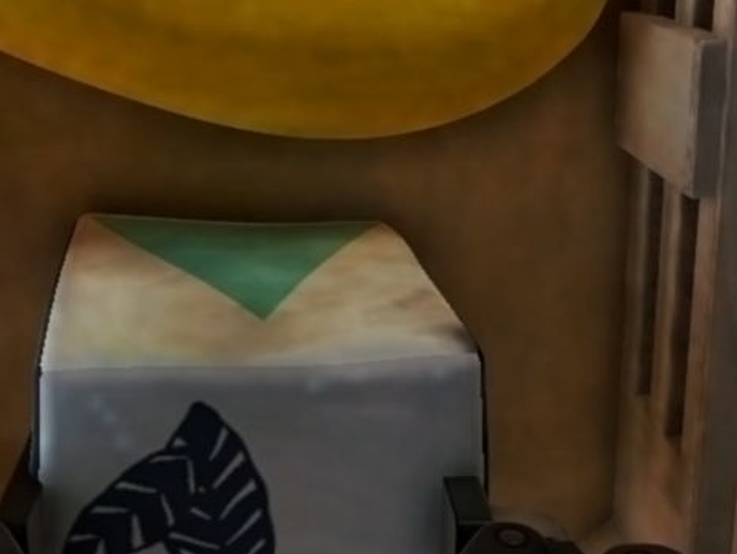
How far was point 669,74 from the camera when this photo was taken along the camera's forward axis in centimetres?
21.9

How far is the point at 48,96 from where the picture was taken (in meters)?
0.244

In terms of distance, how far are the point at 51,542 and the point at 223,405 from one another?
0.040 m

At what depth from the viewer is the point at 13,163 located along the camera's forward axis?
0.817 ft

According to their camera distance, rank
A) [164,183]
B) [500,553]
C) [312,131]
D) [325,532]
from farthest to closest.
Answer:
[164,183], [312,131], [325,532], [500,553]

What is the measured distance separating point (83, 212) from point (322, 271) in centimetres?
7.2

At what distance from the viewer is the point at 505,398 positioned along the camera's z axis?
0.279 m

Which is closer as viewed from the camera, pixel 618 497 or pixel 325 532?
pixel 325 532

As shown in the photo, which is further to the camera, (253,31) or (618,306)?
(618,306)

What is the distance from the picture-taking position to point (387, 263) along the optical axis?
0.222 m

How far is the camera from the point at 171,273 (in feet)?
0.695

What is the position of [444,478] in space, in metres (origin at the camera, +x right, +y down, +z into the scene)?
(0.013, 0.035, 0.193)

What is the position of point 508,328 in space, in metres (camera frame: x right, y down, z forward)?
(0.034, 0.013, 0.273)

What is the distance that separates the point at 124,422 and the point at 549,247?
124mm

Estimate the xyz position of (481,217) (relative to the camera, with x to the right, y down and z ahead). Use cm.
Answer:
(2.7, -1.4, 26.2)

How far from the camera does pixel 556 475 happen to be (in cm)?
28.8

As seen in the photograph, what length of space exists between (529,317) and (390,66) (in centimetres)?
8.7

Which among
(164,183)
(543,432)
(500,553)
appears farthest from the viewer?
(543,432)

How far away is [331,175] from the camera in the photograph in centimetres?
25.6

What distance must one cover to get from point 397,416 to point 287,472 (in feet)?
0.070

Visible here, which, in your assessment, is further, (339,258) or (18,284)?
(18,284)

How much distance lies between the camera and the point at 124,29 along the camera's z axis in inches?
7.97

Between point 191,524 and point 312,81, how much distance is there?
86mm
